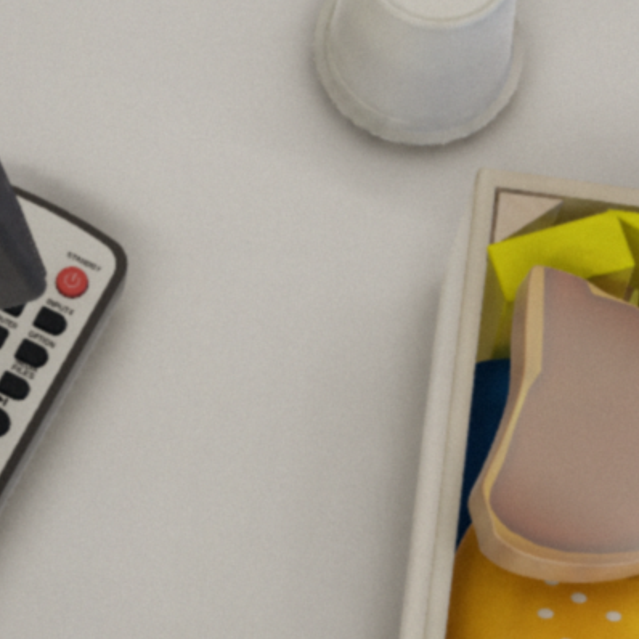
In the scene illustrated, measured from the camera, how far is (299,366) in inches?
31.31

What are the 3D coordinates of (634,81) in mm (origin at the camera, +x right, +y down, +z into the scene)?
(75, -56, 829)

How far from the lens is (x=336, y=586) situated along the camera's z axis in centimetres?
77.6

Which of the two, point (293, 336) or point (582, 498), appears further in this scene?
point (293, 336)

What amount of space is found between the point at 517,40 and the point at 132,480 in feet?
0.47

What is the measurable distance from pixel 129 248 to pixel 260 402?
0.157ft

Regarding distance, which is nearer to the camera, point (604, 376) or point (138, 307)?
point (604, 376)

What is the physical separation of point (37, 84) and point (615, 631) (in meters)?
0.20

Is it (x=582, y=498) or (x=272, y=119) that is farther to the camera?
(x=272, y=119)

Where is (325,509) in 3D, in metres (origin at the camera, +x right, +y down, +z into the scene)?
(0.001, 0.043, 0.783)

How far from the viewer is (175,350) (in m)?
0.79

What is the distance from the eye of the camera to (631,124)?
82.5cm

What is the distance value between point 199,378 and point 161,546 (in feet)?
0.14

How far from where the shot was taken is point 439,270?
2.647ft

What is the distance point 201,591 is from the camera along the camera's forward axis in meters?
0.77

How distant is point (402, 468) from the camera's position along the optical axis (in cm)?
78.8

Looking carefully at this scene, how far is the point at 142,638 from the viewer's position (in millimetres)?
768

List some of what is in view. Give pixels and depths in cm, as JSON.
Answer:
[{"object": "coffee pod", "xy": [451, 34], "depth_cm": 78.1}]
